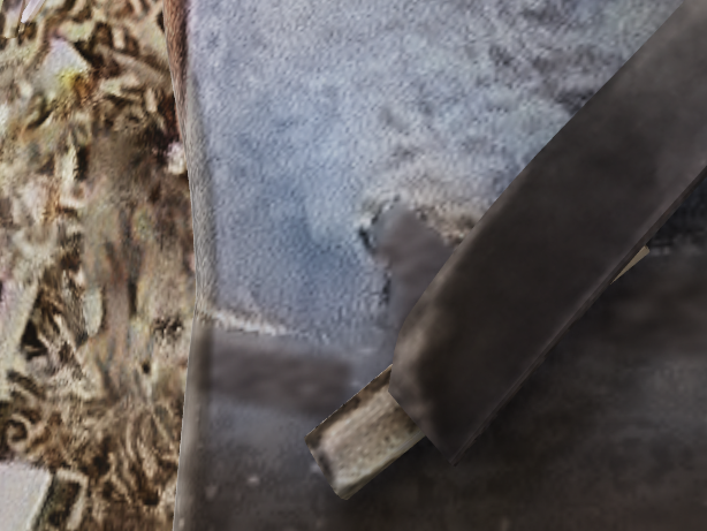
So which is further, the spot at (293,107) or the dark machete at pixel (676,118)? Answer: the spot at (293,107)
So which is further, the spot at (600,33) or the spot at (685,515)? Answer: the spot at (600,33)
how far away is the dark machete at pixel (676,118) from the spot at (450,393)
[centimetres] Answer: 10 centimetres
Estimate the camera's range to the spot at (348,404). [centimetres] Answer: 40 centimetres
